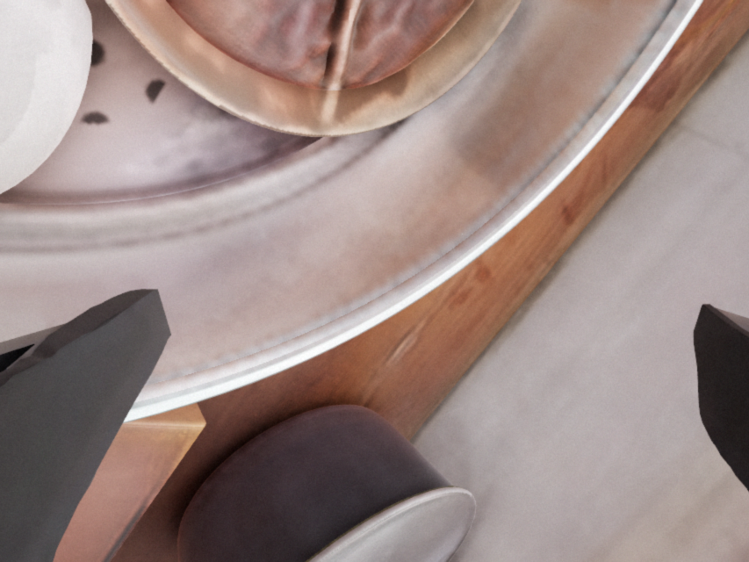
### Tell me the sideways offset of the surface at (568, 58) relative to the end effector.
5.8 cm to the right

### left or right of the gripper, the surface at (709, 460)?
right

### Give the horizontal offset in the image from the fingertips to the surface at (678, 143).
19.9 cm to the right

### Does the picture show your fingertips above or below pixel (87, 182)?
below

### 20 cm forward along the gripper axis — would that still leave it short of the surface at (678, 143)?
yes

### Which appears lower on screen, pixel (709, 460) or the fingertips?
pixel (709, 460)

